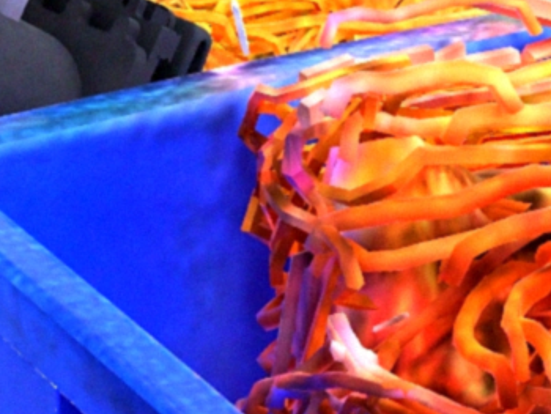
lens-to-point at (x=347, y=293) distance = 67.0 centimeters.
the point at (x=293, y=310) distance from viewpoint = 68.8 centimeters.
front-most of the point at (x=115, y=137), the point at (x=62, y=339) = The point at (x=62, y=339).
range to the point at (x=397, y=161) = 67.2 centimeters.
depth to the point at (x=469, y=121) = 67.3 centimeters.
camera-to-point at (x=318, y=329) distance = 68.3 centimeters.
